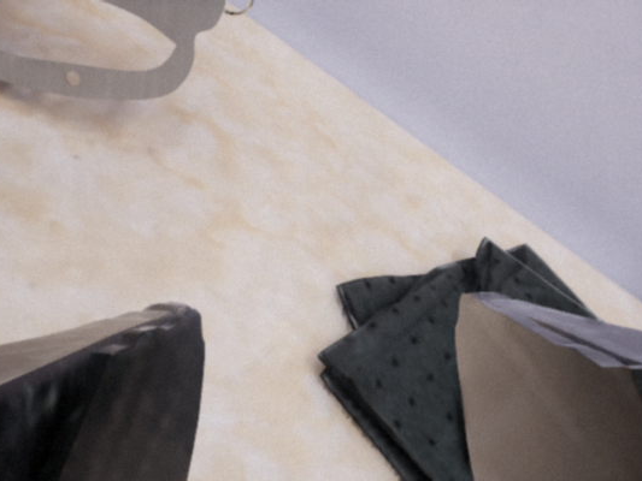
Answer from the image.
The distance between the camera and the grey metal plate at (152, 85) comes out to 38.9 cm.
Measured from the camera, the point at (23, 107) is 40.8 cm away.
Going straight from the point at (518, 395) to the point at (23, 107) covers 38.5 cm.
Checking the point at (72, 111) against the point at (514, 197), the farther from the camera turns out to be the point at (514, 197).
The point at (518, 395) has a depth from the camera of 7.9 cm.
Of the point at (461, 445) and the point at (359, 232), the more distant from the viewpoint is the point at (359, 232).
